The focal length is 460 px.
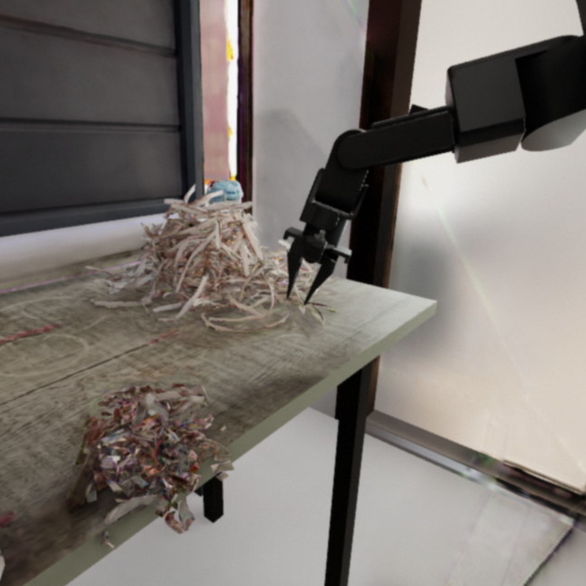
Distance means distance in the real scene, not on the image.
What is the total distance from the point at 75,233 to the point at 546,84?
77.7cm

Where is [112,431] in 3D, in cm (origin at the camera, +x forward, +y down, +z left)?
(36.1, 11.0, 14.3)

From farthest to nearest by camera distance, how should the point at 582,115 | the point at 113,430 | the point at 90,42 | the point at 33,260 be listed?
the point at 90,42
the point at 33,260
the point at 582,115
the point at 113,430

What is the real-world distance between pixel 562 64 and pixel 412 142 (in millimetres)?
183

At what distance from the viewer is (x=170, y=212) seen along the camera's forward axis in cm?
73.3

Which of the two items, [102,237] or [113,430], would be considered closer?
[113,430]

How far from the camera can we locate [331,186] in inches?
25.65

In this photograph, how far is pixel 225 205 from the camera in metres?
0.746

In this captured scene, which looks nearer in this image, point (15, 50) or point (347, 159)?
point (347, 159)

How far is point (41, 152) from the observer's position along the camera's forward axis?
2.746ft

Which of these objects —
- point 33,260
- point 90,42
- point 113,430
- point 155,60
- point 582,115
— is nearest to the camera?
point 113,430

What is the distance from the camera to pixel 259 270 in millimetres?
751

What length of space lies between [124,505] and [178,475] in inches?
1.85

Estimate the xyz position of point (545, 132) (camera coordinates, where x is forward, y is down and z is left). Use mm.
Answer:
(576, -197, -311)

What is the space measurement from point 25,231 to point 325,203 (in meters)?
0.565

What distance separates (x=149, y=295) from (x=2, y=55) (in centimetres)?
45.5

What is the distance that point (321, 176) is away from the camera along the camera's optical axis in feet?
2.168

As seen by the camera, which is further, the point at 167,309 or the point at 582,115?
the point at 167,309

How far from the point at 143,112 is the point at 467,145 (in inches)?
27.36

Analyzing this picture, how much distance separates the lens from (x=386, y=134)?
0.603 m

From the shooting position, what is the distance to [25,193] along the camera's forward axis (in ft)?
2.726

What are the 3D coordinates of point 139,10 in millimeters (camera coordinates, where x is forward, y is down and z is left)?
(927, -560, 305)

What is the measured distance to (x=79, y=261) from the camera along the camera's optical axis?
848 mm
